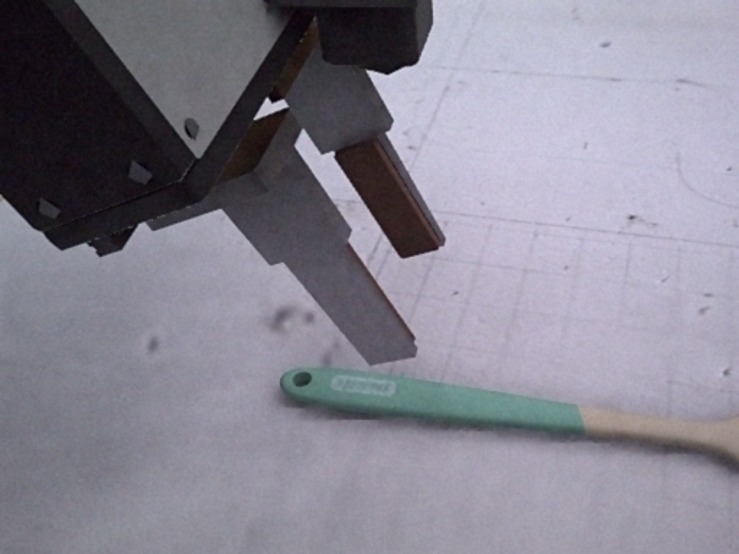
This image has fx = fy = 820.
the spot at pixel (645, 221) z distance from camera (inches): 13.7
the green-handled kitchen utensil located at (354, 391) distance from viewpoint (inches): 11.2
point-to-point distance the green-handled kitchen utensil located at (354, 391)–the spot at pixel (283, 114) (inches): 4.8
